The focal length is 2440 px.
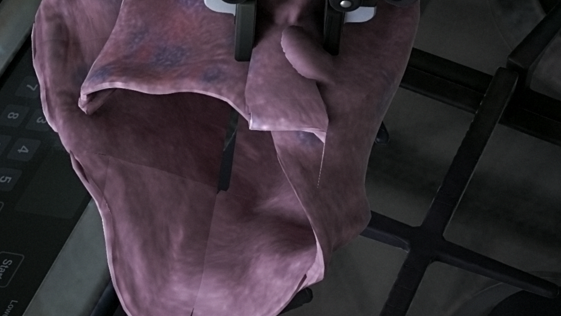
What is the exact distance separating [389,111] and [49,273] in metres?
0.21

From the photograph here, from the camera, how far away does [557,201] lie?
117.7 cm

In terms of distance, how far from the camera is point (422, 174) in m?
1.18

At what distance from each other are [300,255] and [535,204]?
291 millimetres

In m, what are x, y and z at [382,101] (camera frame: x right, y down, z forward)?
(0.038, -0.021, 0.908)

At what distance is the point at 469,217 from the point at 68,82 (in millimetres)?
276

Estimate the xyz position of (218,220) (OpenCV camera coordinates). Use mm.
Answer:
(-24, 24, 935)

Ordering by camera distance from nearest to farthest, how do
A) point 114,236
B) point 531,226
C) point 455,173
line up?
point 114,236
point 455,173
point 531,226

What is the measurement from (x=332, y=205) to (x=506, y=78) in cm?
24.2

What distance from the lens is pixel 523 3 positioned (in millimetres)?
1238

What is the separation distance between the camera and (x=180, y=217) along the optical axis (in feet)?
3.05

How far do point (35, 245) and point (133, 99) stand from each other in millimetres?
165

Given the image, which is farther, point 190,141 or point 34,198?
point 34,198

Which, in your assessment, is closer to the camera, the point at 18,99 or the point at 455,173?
the point at 455,173

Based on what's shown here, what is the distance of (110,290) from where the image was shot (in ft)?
3.50

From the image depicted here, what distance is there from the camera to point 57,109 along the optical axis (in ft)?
3.12

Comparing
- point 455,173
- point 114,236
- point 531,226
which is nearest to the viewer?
point 114,236

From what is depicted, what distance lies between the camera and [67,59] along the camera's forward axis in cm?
97.1

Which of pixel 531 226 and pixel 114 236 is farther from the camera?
pixel 531 226

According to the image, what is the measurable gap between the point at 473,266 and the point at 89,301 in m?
0.17

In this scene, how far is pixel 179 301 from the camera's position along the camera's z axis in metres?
0.92

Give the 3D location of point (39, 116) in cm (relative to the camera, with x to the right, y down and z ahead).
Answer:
(-11.4, -2.0, 115.6)

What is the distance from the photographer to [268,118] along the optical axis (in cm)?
89.2
